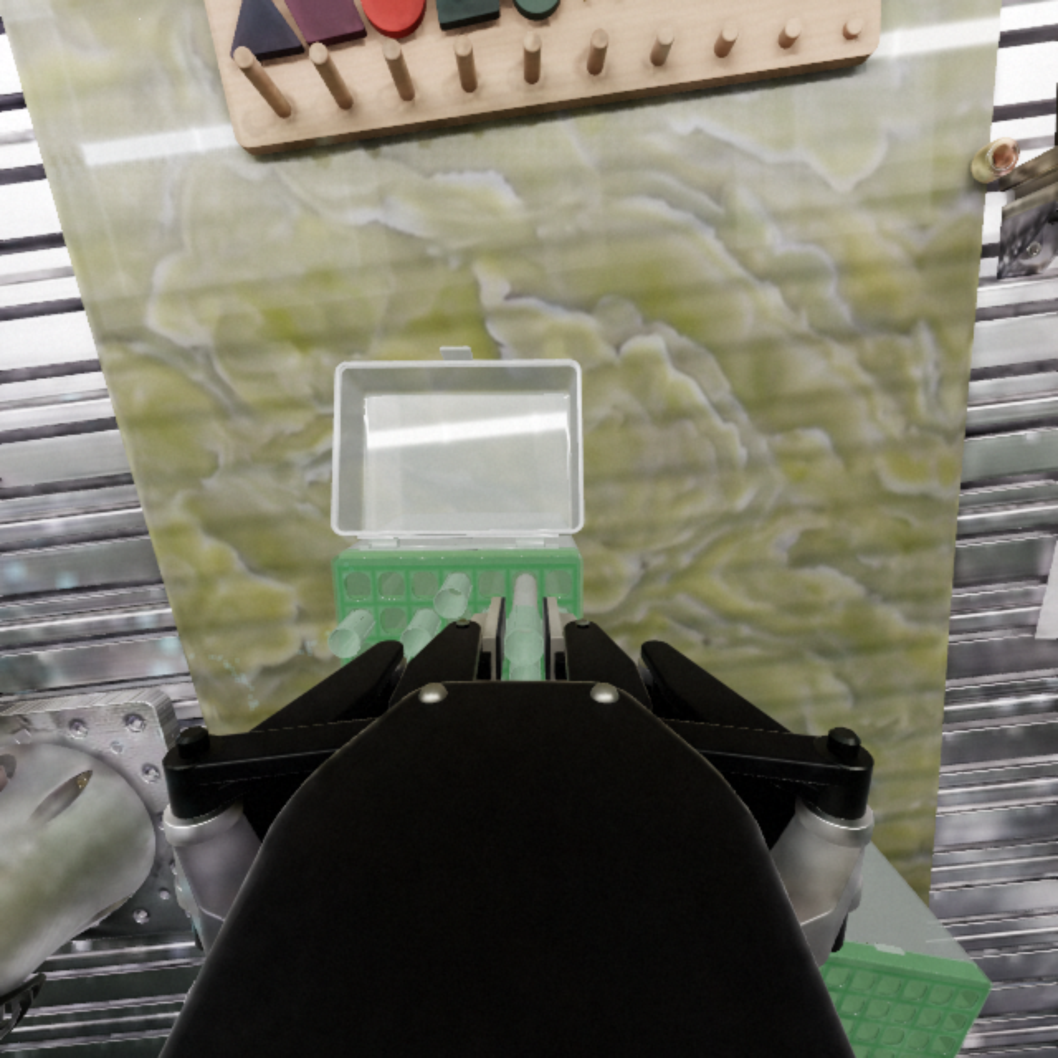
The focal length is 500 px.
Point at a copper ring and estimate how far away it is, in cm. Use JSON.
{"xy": [1000, 152], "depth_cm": 31.8}
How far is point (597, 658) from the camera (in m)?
0.128
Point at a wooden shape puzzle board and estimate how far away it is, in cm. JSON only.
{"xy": [495, 63], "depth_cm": 30.3}
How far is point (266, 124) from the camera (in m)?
0.310
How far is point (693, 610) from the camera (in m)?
0.389
